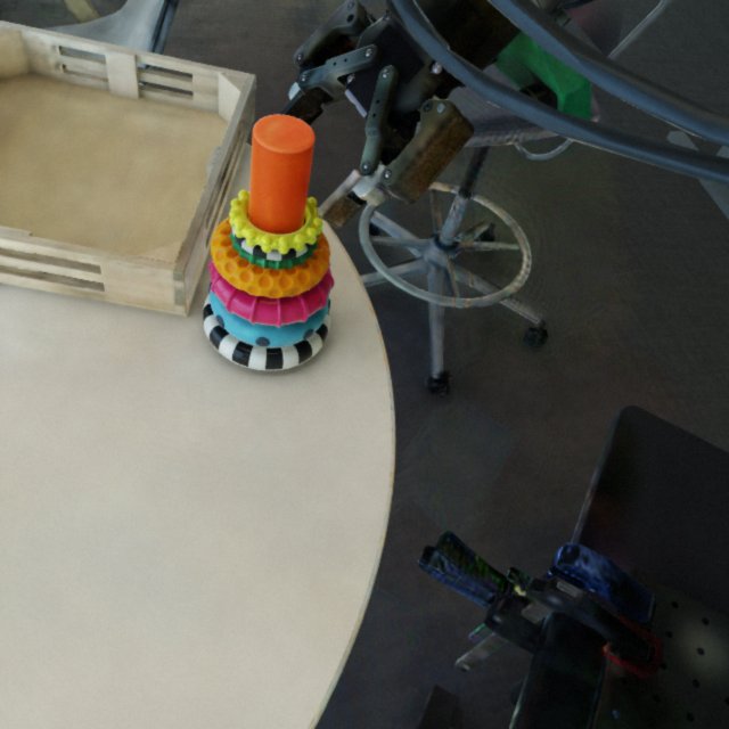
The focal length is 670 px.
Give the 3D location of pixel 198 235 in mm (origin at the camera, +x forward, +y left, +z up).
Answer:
(555, 138, 107)

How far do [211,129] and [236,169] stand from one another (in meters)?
0.070

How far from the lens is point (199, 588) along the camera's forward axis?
1.425 ft

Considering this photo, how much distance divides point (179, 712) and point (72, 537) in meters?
0.132

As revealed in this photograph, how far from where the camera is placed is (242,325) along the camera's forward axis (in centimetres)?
51.1

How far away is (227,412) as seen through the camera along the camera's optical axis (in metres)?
0.517

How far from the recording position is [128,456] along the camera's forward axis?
1.577ft

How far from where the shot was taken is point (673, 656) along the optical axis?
50.1 cm

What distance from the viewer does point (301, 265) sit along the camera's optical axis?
48.6 cm

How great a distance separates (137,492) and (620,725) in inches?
14.69

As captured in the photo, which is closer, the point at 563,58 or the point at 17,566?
the point at 563,58

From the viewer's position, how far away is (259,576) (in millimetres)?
445

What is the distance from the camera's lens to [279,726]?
395mm

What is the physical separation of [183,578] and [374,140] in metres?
0.303

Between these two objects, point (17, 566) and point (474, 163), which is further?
point (474, 163)

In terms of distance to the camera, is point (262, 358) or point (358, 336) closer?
point (262, 358)

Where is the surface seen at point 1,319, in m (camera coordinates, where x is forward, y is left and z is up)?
(0.532, 0.288, 0.036)
